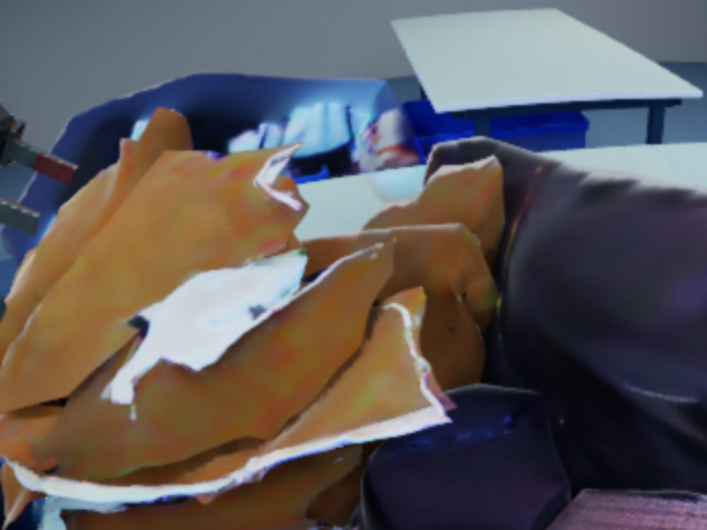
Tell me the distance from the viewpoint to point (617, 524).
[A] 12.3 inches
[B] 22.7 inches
B
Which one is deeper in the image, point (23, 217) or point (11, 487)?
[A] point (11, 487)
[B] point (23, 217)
A
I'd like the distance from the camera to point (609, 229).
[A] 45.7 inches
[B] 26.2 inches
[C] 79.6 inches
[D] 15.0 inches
B
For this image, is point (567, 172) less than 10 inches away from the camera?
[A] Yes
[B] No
B
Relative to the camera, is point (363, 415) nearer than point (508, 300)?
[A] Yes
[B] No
A
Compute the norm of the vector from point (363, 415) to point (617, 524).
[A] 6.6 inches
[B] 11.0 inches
B
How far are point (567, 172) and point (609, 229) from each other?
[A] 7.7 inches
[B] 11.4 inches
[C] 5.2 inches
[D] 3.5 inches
A
